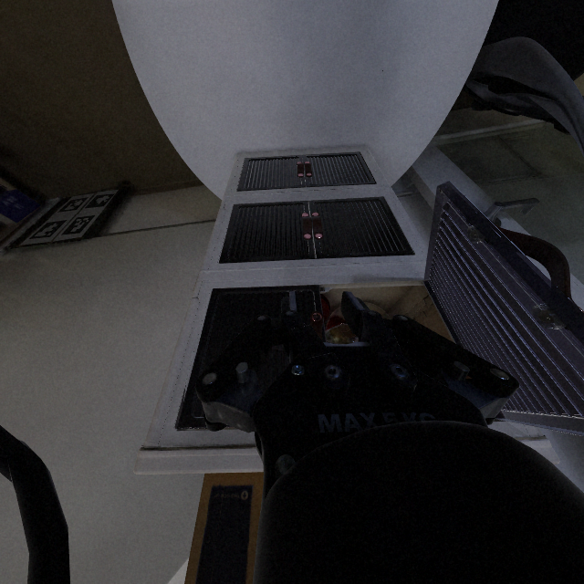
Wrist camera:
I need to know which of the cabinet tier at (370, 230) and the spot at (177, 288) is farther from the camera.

The spot at (177, 288)

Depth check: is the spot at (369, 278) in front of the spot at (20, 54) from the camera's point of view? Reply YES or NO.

YES

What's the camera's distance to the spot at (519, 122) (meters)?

About 0.903 meters

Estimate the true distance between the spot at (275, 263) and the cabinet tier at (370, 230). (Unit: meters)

About 0.232 meters

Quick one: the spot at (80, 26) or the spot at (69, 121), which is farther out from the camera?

The spot at (69, 121)

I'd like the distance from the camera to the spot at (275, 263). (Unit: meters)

About 0.349 meters

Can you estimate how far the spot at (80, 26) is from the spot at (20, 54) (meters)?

About 0.377 meters

